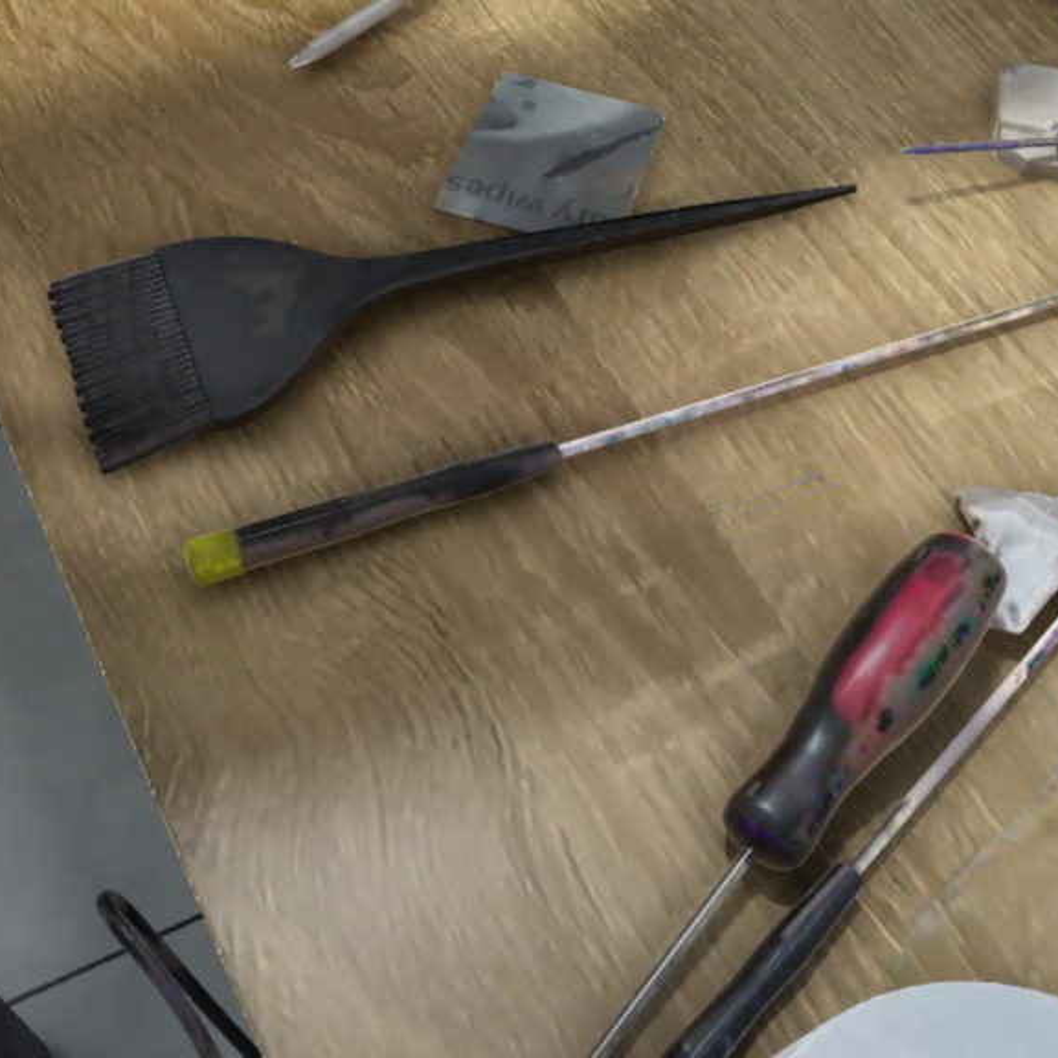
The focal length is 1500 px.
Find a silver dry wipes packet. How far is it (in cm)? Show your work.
Position in the image: (557, 158)
Edge pixels: (466, 140), (638, 184)
Size in pixels = √((638 − 466)² + (184 − 140)²) = 178 px
Real size ≈ 4.6 cm
Distance = focal length × real size ÷ size in pixels = 1500 × 4.6 ÷ 178 = 38.8 cm
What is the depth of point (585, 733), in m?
0.311
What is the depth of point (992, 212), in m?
0.390
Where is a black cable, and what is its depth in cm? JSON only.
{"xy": [171, 968], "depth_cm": 32.4}
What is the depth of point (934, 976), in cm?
28.9
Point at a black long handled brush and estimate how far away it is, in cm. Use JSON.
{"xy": [180, 329], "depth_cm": 35.2}
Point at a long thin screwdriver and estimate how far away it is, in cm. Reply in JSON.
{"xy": [788, 932], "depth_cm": 28.3}
